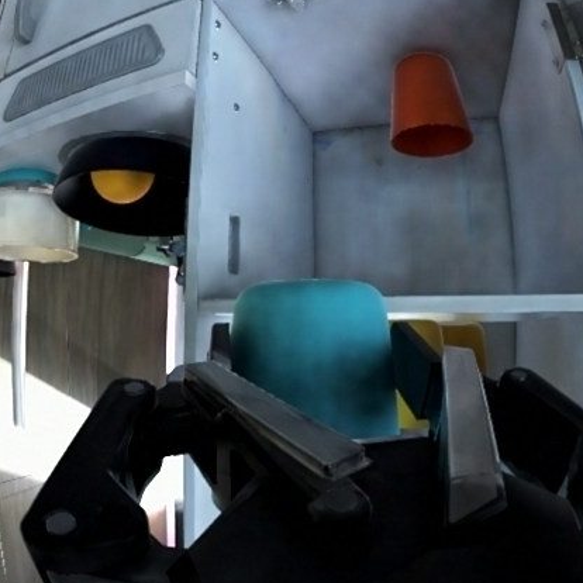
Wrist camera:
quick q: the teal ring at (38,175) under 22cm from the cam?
No.
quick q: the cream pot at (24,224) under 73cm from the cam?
Yes.
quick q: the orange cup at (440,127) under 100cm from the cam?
Yes.
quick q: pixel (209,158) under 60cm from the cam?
Yes.
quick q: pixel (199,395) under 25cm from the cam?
Yes.
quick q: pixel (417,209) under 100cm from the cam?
Yes.
